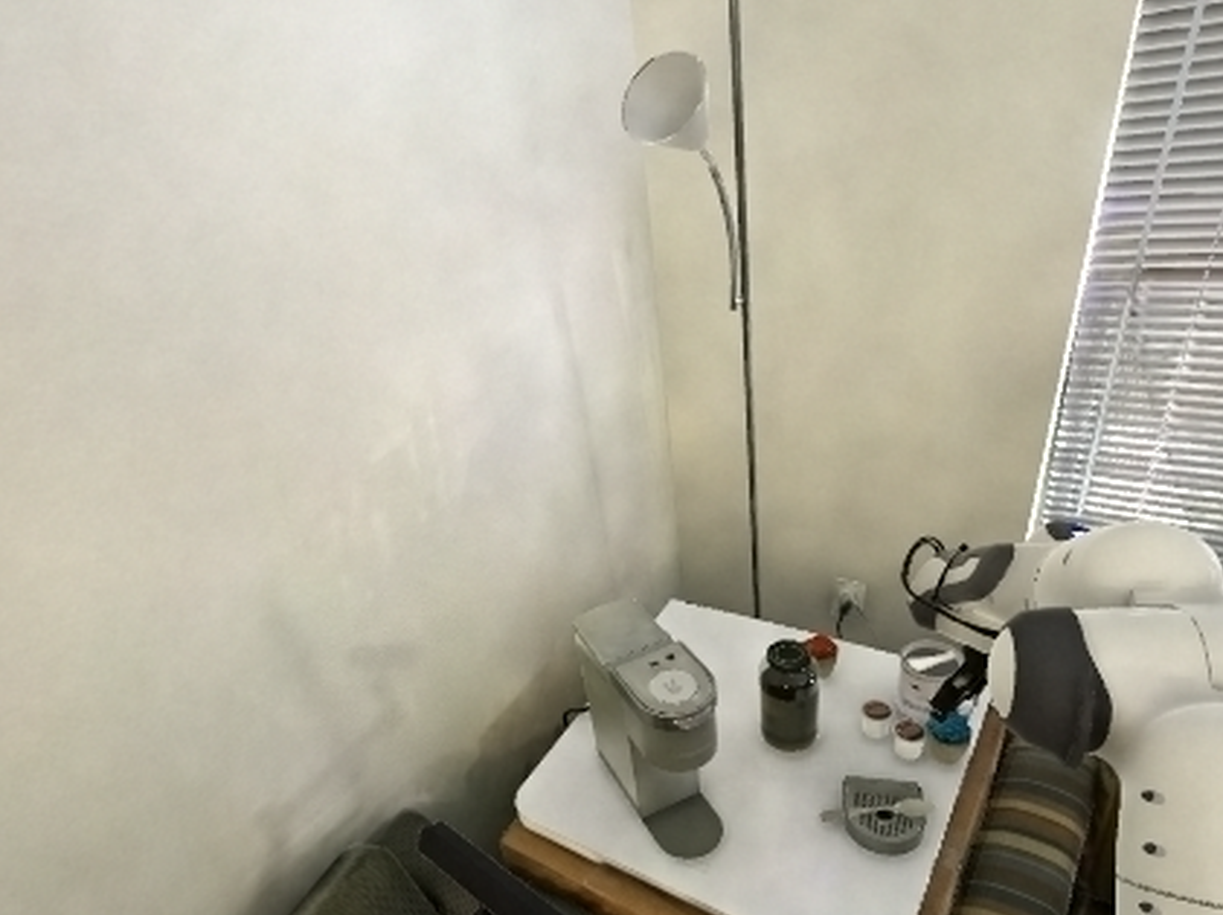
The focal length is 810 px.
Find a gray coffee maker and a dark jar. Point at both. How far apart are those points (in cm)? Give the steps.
Gray coffee maker: pixel (652, 698), depth ≈ 106.2 cm
Dark jar: pixel (791, 710), depth ≈ 126.4 cm
Offset in the image plane ≈ 26.2 cm
Depth offset = 126.4 − 106.2 = 20.2 cm
Distance = √(offset in the image plane² + depth offset²) = √(26.2² + 20.2²) = 33.1 cm
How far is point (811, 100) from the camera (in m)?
1.389
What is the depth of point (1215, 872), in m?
0.438
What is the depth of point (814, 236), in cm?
151.0
